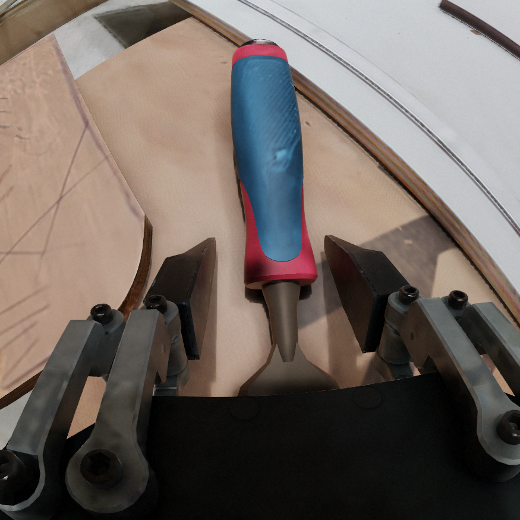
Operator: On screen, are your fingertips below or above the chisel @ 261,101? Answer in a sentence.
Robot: In the photo, the fingertips are below the chisel @ 261,101.
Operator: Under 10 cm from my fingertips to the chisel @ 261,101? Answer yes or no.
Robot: Yes
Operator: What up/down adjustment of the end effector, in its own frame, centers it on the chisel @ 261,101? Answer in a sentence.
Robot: You'd move 5.9 cm up.
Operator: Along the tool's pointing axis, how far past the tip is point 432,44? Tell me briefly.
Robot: Still 12.4 cm.
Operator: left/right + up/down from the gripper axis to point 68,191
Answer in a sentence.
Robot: Go 9.8 cm left and 2.3 cm up.
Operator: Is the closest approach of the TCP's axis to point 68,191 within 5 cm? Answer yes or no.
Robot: No
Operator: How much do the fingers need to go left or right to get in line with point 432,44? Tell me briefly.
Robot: Around 14.5 cm right.
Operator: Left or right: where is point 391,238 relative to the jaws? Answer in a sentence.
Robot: For point 391,238, it's right.
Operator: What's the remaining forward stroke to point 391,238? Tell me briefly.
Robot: Around 1.1 cm forward.
